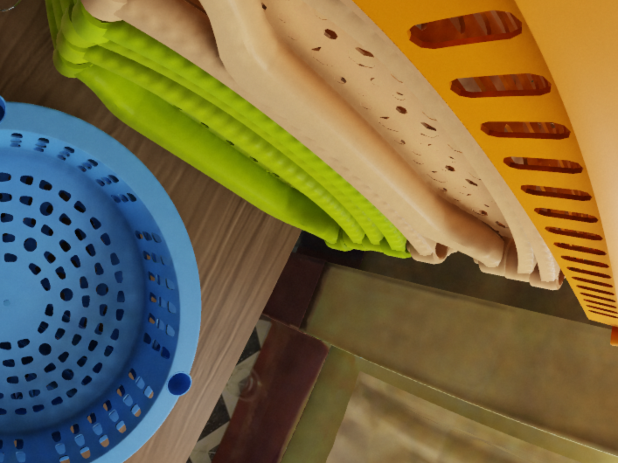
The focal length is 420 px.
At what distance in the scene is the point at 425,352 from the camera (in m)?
0.871

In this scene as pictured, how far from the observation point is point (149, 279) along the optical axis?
1.085ft

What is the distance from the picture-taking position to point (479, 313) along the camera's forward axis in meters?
0.821

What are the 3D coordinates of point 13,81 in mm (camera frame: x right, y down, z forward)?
(-248, -131, 277)

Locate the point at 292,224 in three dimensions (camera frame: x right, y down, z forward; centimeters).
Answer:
(-1.7, -0.7, 41.8)

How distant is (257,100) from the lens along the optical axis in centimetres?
20.3

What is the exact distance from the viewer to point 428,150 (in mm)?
241

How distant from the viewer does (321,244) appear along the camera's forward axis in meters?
1.379

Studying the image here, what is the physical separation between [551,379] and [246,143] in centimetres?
71.2

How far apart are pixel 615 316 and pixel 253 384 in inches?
49.17

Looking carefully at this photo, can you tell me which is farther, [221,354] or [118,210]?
[221,354]

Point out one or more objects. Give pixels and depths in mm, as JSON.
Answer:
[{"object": "peach crate", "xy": [256, 44], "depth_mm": 165}]

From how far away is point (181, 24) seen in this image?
0.169 m

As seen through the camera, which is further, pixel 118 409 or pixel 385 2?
pixel 118 409

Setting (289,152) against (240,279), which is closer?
(289,152)

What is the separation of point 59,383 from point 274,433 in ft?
3.373

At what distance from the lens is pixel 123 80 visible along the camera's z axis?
27.7 centimetres

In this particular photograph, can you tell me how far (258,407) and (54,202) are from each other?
1.167 metres
